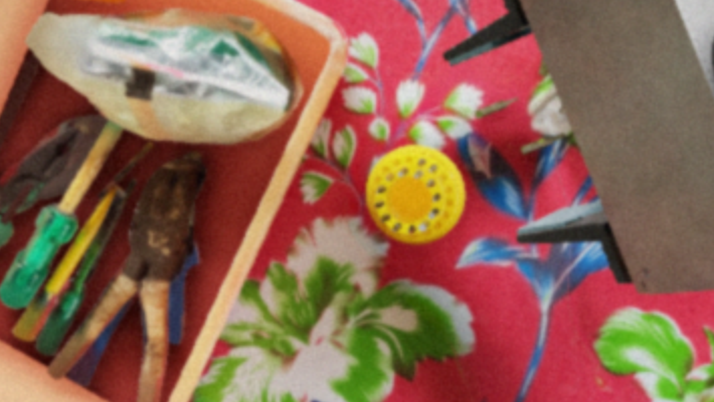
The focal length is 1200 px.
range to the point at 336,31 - 606 millimeters
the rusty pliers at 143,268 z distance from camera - 695 millimeters
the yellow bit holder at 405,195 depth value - 671 millimeters
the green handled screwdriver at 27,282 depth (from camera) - 711 millimeters
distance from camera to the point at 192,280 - 709 millimeters
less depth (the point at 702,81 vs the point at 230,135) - the point at 702,81
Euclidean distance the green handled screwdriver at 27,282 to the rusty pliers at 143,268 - 74 millimeters
